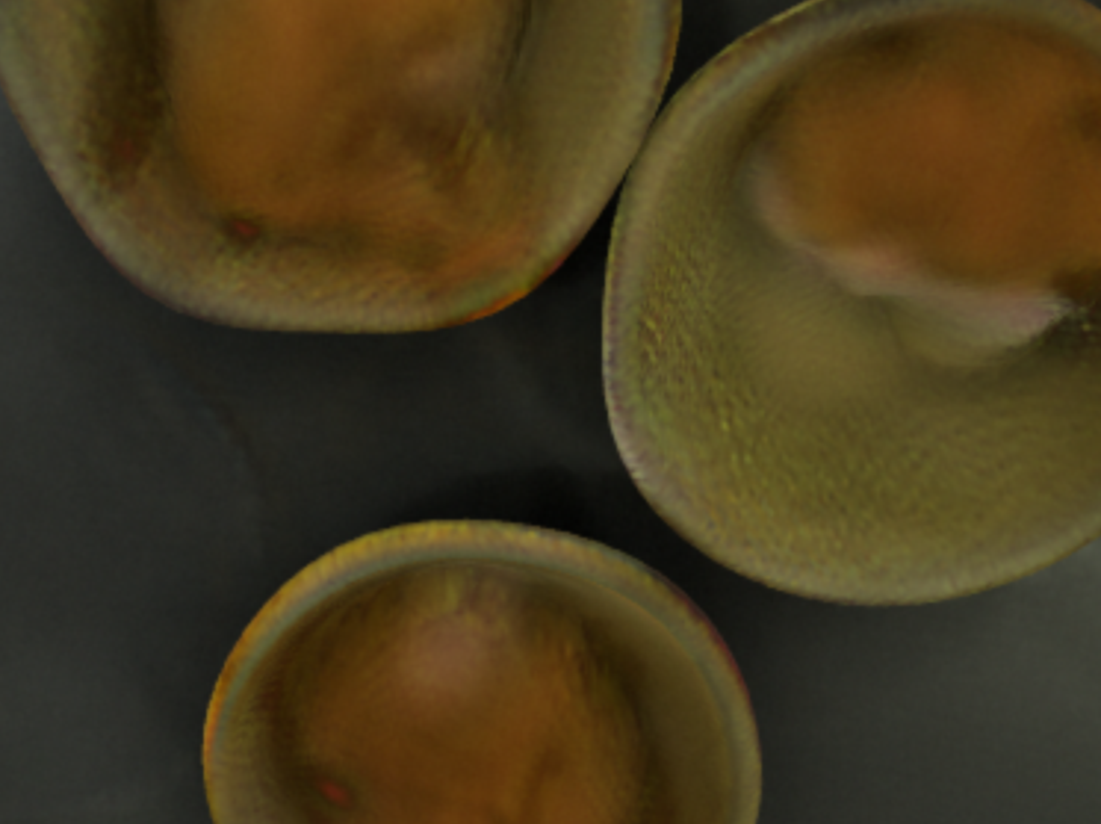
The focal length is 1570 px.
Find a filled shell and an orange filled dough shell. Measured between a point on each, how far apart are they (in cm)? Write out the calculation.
Filled shell: pixel (1002, 382), depth ≈ 14.4 cm
Orange filled dough shell: pixel (464, 801), depth ≈ 14.7 cm
Offset in the image plane ≈ 6.3 cm
Depth offset = 14.7 - 14.4 = 0.3 cm
Distance = sqrt(offset in the image plane^2 + depth offset^2) = sqrt(6.3^2 + 0.3^2) = 6.3 cm
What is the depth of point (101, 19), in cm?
12.9
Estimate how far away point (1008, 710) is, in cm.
16.5
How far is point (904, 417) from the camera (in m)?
0.148
